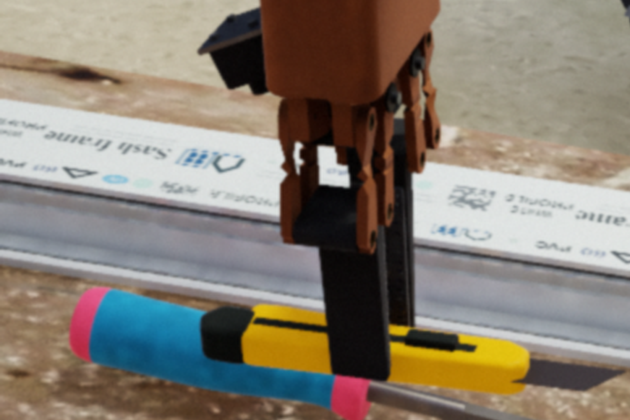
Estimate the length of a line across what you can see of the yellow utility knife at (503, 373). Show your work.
Actual size ≈ 2.0 cm
Edges: (501, 393), (507, 340)
Size in the image = √((507 - 501)² + (393 - 340)²) = 53 px
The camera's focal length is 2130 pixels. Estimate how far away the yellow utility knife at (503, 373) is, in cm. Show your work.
Depth = focal length · actual size / size in the image = 2130 · 2.0 / 53 = 80.4 cm
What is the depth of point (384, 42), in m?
0.697
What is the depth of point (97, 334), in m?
0.863
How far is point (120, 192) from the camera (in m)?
0.949
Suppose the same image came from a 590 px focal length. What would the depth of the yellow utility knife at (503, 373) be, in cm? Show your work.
Depth = focal length · actual size / size in the image = 590 · 2.0 / 53 = 22.3 cm
